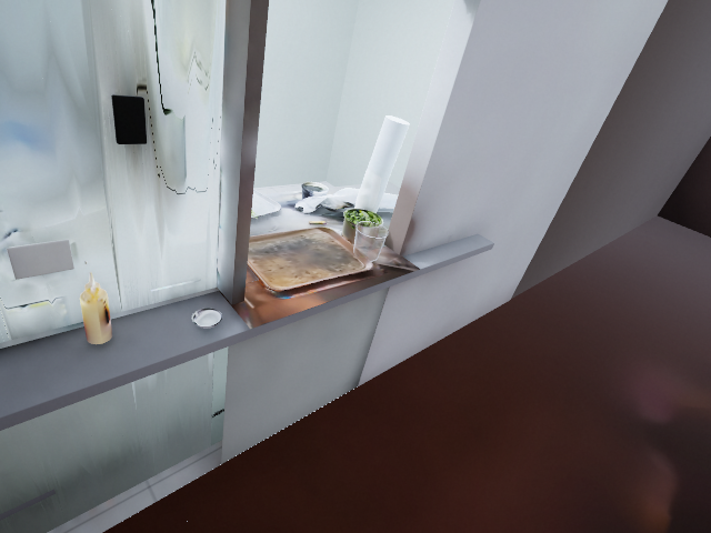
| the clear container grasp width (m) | 0.1 |
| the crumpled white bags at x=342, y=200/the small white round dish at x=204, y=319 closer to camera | small white round dish |
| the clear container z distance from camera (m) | 1.5 |
